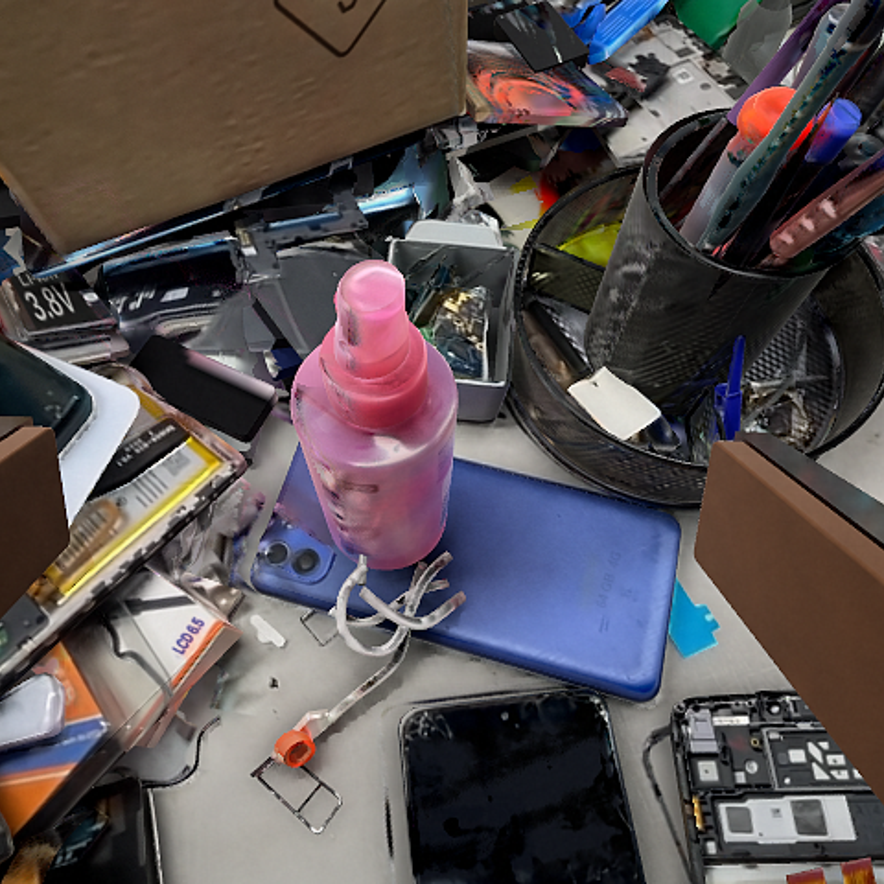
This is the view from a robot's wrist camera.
Input: Distance between end-effector fingertips and the pink spray bottle at <380, 470>? Round it.
Output: 0.11 m
Input: Along the direction of approach, how far does the black battery at <56, 295> lie ahead of the tips? Round it.
Output: 0.22 m
Input: I'm teleoperating. How do I nudge the gripper in its own frame to get to pixel <80, 144>? Round it.
Output: left: 0.11 m, up: 0.05 m and forward: 0.19 m
Input: camera view, up or down, to get the fingers pointed at pixel <785, 829>
Output: down
Input: Say whether the arm needs to shift left or right to align with the black battery at <56, 295>.
Output: left
Input: How far must I push the gripper forward so the fingertips line up with pixel <785, 829>? Round it.
Output: 0.11 m
